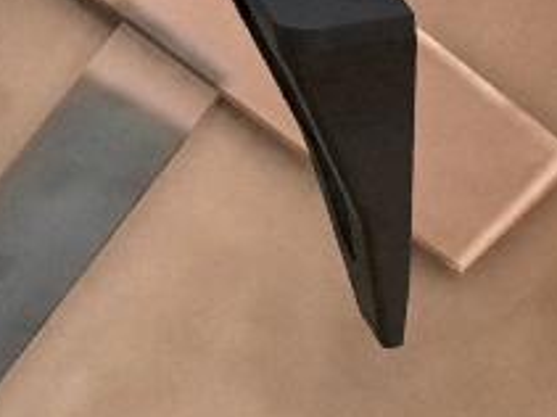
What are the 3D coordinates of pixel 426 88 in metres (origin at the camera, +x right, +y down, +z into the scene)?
(0.031, -0.026, 0.627)

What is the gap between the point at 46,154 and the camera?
0.633 metres

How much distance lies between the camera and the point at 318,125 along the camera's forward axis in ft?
1.455

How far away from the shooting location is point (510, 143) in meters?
0.618

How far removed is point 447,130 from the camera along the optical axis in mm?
621

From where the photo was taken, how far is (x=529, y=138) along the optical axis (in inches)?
24.34

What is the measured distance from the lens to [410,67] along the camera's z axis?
0.438 m

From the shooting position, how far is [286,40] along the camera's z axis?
43.1 cm

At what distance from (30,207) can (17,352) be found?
0.035 meters

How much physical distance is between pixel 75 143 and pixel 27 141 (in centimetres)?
1.0

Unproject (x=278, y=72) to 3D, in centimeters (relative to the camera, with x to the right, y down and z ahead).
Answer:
(0.0, -2.2, 48.4)

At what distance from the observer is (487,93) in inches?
24.60

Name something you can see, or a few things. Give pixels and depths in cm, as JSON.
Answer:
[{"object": "long steel ruler", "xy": [101, 157], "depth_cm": 63.1}]
